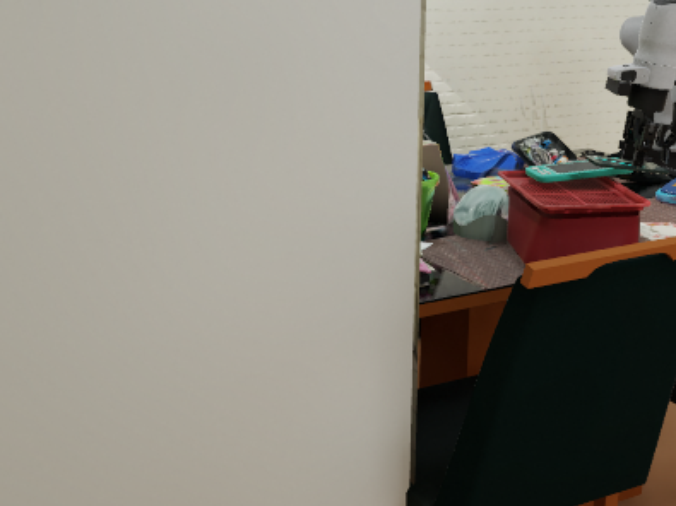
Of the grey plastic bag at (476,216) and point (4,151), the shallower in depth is point (4,151).
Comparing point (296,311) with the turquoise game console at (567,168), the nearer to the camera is point (296,311).
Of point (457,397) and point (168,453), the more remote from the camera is point (457,397).
